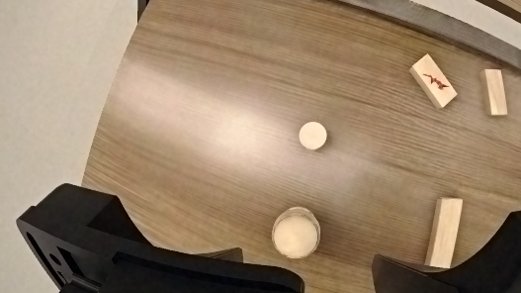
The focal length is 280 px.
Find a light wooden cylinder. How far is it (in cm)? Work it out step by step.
Pixel: (312, 140)
Endpoints: (305, 124), (320, 147)
Apparent size = √((320 - 305)² + (147 - 124)²) = 27 px
Physical size ≈ 2.8 cm
Distance from the camera = focal length × physical size / apparent size = 280 × 2.8 / 27 = 29.0 cm
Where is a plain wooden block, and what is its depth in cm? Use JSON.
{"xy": [498, 106], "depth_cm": 30.2}
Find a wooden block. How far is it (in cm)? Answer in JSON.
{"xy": [431, 74], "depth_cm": 31.4}
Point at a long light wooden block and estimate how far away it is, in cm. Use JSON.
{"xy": [443, 244], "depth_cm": 27.9}
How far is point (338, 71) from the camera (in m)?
0.337
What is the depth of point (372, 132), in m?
0.322
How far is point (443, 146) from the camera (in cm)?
31.3
